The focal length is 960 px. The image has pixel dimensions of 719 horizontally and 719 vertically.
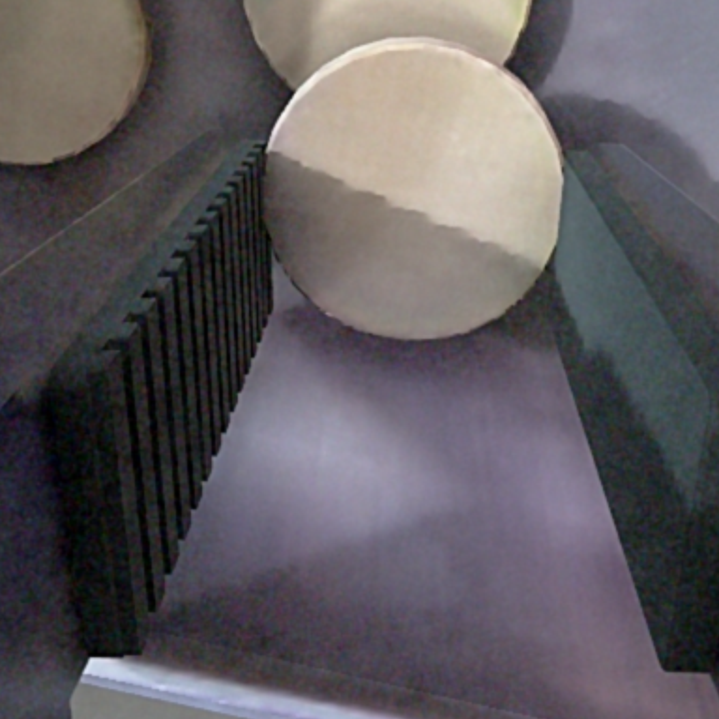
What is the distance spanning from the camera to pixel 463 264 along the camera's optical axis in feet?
0.36

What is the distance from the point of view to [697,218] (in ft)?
0.26

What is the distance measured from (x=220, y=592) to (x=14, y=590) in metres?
0.04

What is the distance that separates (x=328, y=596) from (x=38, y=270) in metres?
0.04

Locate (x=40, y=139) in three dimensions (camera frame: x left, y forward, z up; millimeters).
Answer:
(40, 125, 28)

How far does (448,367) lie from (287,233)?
29mm

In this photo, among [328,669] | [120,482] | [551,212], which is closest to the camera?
[120,482]

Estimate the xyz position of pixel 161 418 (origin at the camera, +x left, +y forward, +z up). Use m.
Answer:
(0.013, 0.066, -0.004)

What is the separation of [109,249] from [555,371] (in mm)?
77

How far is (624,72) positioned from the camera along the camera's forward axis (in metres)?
0.12

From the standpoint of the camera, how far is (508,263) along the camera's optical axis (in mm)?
111

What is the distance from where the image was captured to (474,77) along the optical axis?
10.1cm

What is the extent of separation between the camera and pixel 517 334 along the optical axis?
13.4 cm

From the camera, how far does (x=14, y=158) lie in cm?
12.6

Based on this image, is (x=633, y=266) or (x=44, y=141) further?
(x=44, y=141)

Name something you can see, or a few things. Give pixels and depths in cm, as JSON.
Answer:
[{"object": "wooden disc", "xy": [369, 191], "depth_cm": 10.8}]

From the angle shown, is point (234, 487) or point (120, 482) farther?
point (234, 487)

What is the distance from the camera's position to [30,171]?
0.430ft
